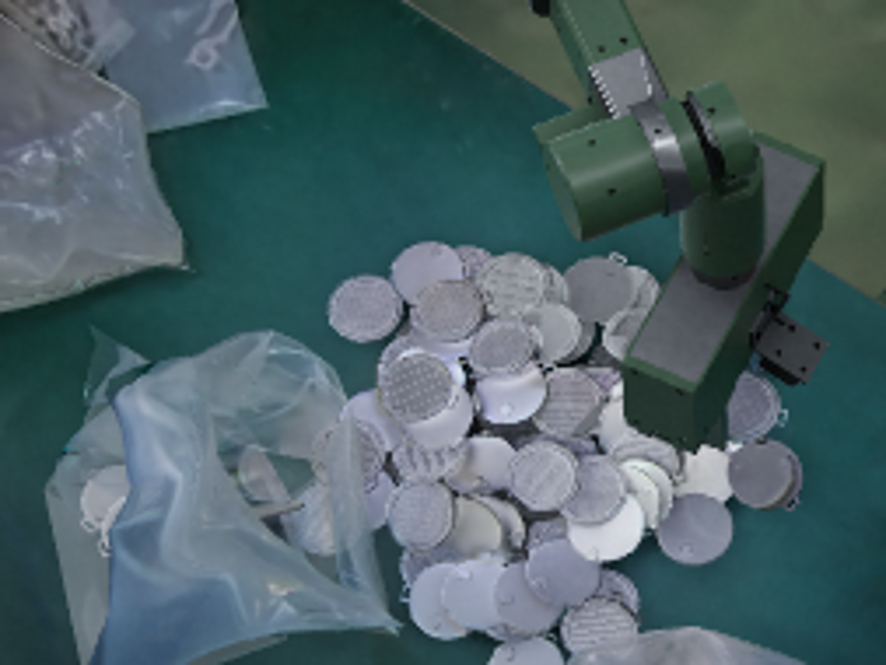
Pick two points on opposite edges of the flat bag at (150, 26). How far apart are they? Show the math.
True span ≈ 8.3 cm
Edge pixels: (94, 44), (234, 1)
Span in the image = √((234 − 94)² + (44 − 1)²) = 146 px
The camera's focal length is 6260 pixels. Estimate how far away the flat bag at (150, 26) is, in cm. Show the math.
Depth = focal length × true span / span in the image = 6260 × 8.3 / 146 = 355.9 cm
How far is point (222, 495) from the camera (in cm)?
337.6
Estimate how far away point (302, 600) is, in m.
3.350
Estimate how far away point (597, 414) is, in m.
3.441
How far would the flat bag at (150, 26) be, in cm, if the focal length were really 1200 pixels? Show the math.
Depth = focal length × true span / span in the image = 1200 × 8.3 / 146 = 68.2 cm
